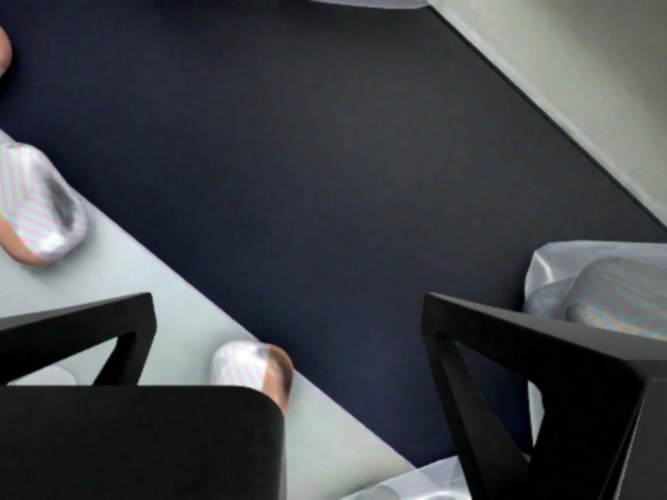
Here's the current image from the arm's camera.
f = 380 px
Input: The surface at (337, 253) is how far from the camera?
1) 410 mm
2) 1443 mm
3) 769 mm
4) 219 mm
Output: 4
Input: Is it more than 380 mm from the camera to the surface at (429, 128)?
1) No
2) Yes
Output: 1
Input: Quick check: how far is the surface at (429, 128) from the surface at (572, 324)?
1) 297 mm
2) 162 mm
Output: 2
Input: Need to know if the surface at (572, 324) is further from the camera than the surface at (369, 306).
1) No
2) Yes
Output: 1
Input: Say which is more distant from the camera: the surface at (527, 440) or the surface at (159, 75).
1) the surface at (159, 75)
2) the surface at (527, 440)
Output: 2
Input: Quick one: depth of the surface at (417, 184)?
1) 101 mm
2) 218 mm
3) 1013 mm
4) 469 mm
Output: 2
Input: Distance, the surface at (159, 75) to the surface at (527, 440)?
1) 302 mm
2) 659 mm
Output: 1
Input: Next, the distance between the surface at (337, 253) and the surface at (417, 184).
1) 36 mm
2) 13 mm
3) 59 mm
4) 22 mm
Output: 3
